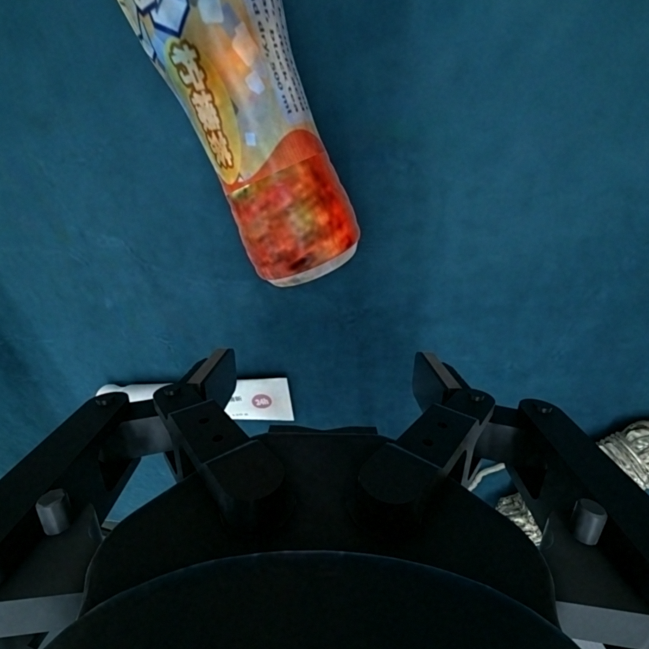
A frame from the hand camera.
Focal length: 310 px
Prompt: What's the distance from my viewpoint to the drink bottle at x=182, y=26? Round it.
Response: 0.12 meters

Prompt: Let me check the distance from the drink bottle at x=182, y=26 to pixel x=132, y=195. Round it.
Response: 0.13 meters

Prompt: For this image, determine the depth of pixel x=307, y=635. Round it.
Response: 0.02 meters

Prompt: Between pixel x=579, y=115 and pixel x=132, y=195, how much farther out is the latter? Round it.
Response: 0.05 meters

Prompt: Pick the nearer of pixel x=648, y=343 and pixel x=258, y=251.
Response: pixel x=258, y=251

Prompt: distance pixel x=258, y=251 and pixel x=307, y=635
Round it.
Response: 0.16 meters

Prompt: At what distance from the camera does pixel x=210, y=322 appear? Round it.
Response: 0.27 meters

